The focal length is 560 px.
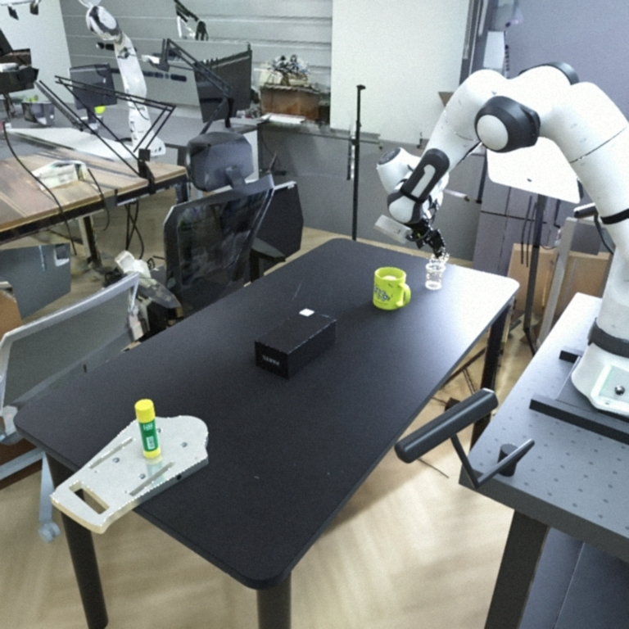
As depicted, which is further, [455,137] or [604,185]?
[455,137]

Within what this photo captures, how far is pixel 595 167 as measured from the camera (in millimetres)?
953

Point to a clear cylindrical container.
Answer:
(437,270)

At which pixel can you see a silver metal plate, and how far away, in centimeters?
(119, 462), 102.7 centimeters

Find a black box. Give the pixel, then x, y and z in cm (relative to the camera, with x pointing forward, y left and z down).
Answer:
(301,331), at (134.5, 3.1, 4.0)

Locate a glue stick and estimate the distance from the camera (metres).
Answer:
(146, 436), 1.011 metres

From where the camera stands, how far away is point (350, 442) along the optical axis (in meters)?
1.107

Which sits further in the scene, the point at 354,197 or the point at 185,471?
the point at 354,197

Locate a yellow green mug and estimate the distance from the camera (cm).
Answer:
(383, 287), 156.4 cm

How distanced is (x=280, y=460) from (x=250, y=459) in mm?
58

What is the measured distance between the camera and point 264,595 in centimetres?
92.0

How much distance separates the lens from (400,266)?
1.865m

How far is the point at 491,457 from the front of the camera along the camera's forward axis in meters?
1.023

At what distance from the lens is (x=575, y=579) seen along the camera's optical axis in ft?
4.597

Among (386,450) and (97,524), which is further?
(386,450)

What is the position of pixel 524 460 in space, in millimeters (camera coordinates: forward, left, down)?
(1016, -382, 266)

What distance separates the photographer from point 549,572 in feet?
5.020

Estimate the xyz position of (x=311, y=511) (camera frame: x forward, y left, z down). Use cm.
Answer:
(95.5, 0.5, 33.6)

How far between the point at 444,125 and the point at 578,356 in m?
0.605

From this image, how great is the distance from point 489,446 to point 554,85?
668 millimetres

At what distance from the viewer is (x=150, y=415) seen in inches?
39.14

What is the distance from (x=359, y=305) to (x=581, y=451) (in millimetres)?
738
